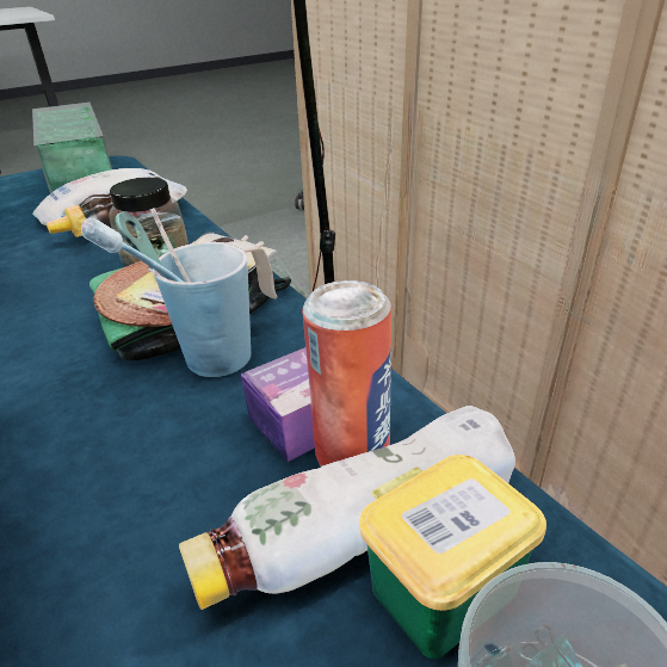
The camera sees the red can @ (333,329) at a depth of 35 centimeters.
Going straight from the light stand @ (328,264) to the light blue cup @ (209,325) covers 69 centimeters.
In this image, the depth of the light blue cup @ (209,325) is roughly 51 centimeters.
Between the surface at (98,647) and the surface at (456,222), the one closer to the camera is the surface at (98,647).
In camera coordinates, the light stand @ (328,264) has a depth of 118 centimeters.
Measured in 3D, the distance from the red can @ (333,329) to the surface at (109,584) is 22 centimeters.
